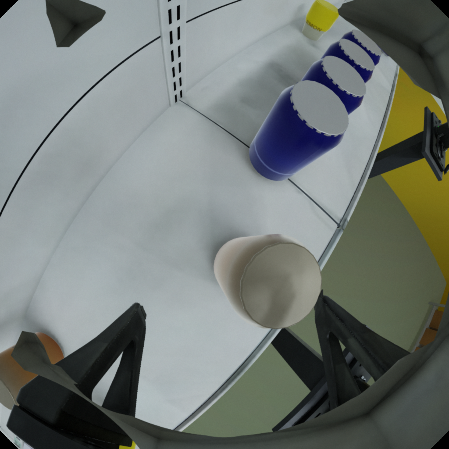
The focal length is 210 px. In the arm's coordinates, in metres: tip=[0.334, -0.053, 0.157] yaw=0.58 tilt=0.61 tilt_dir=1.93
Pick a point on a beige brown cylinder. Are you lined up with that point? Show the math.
Beige brown cylinder: at (291, 283)
Where the gripper would land if lowered straight down: (211, 273)
Error right in the image ≈ 0.039 m
Error up in the image ≈ 0.010 m, ignoring height (the point only appears below the landing spot because of the viewpoint)
Image right, in the arm's axes = (cos(yaw), sin(yaw)) = (cos(0.58), sin(0.58)) = (0.836, 0.548)
Image up, in the arm's axes = (-sin(yaw), cos(yaw)) = (-0.548, 0.836)
Move = error right * image right + error up * image up = 0.039 * (0.836, 0.548) + 0.010 * (-0.548, 0.836) = (0.027, 0.030) m
Goal = tip + move = (0.334, -0.053) + (0.027, 0.030) = (0.361, -0.023) m
Distance to move = sqrt(0.027^2 + 0.030^2) = 0.040 m
Lined up (within 0.02 m)? 0.040 >= 0.02, so no
